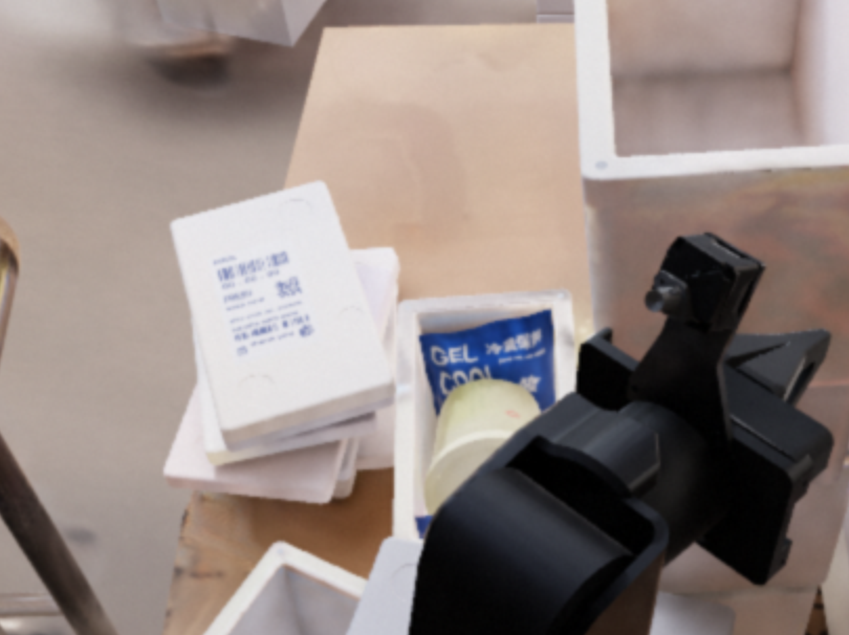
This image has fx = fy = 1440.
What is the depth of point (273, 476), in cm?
119.8
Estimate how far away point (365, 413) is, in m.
1.200
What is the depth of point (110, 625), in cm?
198.5
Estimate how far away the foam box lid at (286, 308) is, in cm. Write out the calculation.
Physical size ≈ 14.4 cm
Edges: (197, 333), (362, 288)
Size in the image = √((362 - 197)² + (333 - 288)²) = 171 px
Depth = focal length × physical size / size in the image = 1440 × 14.4 / 171 = 121.3 cm
